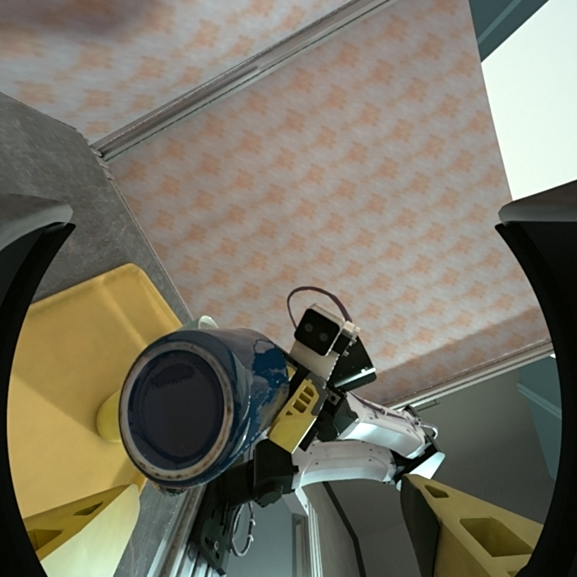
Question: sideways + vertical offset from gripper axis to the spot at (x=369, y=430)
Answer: Right: 14.0 cm, down: 20.9 cm

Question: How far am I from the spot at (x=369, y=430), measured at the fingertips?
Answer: 36.6 cm

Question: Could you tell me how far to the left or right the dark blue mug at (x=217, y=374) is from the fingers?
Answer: Left: 3.1 cm

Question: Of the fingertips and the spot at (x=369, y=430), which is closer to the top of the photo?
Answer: The spot at (x=369, y=430)

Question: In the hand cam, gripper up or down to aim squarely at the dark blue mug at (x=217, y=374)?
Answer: Up

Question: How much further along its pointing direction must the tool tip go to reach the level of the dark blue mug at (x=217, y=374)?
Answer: 4.5 cm

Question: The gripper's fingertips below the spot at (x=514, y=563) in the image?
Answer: No

